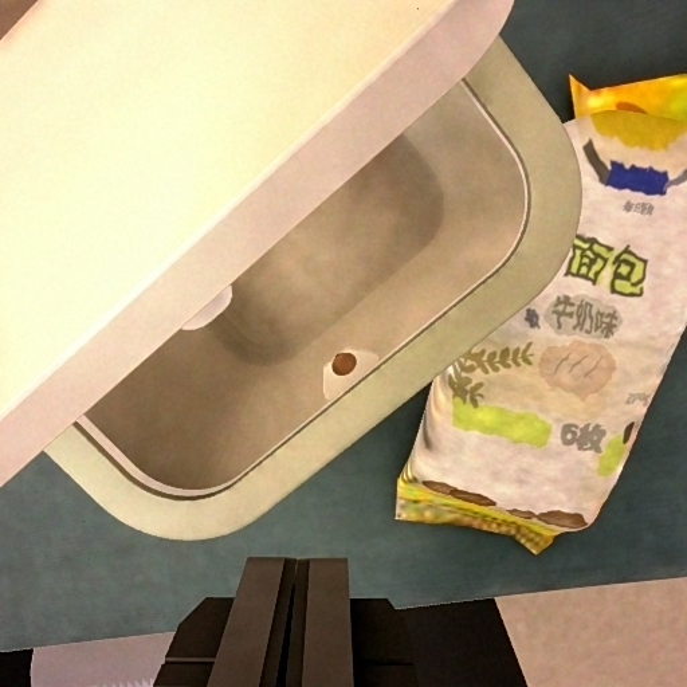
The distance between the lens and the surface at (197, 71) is 7 cm.
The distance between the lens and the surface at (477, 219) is 20 cm.
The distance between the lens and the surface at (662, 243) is 24 cm.
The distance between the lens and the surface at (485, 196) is 19 cm.
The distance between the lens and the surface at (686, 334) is 29 cm.
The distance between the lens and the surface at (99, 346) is 6 cm.
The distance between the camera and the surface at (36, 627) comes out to 33 cm.
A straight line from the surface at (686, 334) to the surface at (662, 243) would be 7 cm long.
